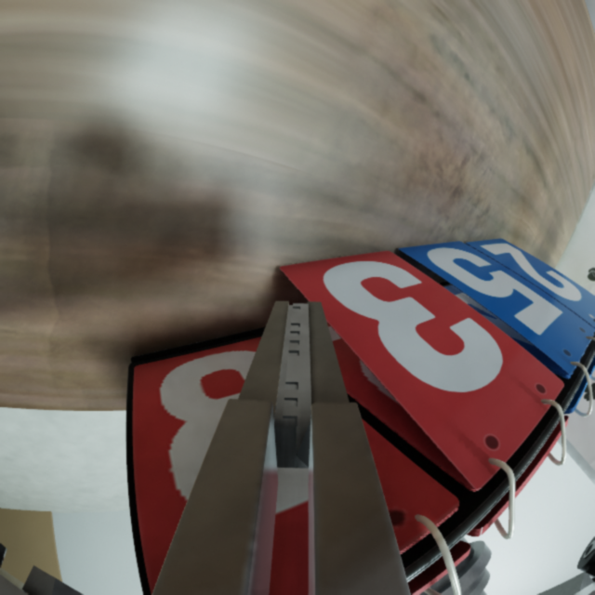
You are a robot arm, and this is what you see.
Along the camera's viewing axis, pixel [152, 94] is 9 cm out.
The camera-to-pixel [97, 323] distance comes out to 13 cm.
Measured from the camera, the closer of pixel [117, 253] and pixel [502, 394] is pixel [502, 394].
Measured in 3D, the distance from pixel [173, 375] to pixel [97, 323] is 5 cm.
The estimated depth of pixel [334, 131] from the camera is 13 cm.
